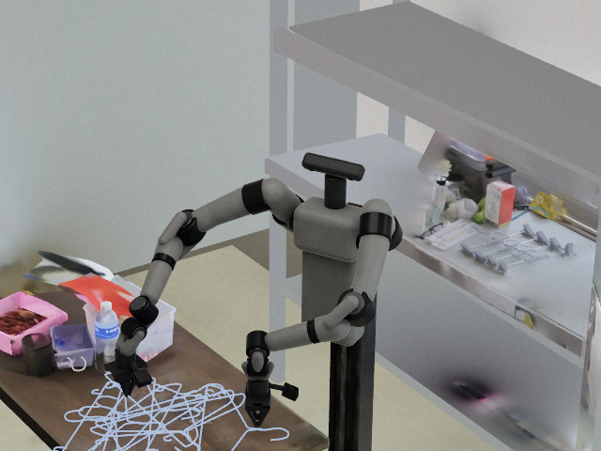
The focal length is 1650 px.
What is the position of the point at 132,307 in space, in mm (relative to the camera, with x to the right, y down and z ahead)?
(-449, 220, 4408)

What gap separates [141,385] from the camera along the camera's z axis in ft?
14.381

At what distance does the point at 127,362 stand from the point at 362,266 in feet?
2.285

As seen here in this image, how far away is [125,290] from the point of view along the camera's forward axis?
494.5cm

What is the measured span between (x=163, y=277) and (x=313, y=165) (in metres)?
0.507

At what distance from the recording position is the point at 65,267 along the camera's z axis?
528.7 cm

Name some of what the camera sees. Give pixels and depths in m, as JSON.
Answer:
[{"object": "dark cup", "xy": [38, 347], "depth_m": 4.782}, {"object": "purple tub", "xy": [72, 339], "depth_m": 4.885}]

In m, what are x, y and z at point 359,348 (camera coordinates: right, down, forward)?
(0.170, 0.355, 4.767)

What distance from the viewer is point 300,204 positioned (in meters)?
4.562

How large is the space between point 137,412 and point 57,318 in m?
0.511

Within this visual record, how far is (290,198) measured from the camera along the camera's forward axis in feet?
14.787

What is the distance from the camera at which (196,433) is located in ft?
14.230

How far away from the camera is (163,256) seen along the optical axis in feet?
14.751

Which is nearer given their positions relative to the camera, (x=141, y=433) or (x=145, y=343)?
(x=141, y=433)

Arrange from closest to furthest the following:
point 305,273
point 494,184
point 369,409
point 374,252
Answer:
1. point 374,252
2. point 305,273
3. point 369,409
4. point 494,184

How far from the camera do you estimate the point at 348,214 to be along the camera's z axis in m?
4.450

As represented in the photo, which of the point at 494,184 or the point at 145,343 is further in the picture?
the point at 494,184

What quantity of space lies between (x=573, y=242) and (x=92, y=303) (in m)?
1.501
